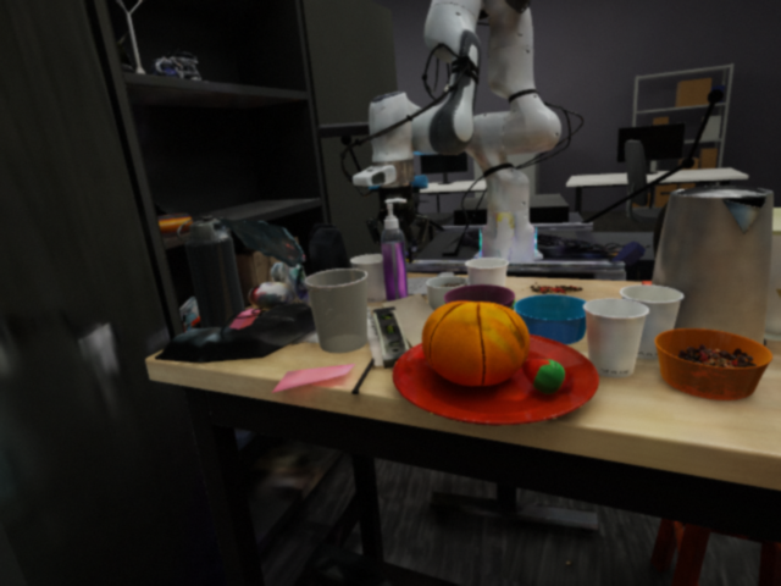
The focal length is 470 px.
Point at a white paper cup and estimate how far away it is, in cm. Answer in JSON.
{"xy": [491, 269], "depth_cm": 84.1}
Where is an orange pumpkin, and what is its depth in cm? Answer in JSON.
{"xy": [452, 347], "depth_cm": 56.7}
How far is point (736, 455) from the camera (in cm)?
46.8
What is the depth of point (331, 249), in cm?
86.9
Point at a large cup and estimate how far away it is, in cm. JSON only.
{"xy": [344, 333], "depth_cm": 73.9}
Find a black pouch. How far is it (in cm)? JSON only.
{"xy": [262, 329], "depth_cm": 80.3}
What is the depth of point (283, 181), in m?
1.834
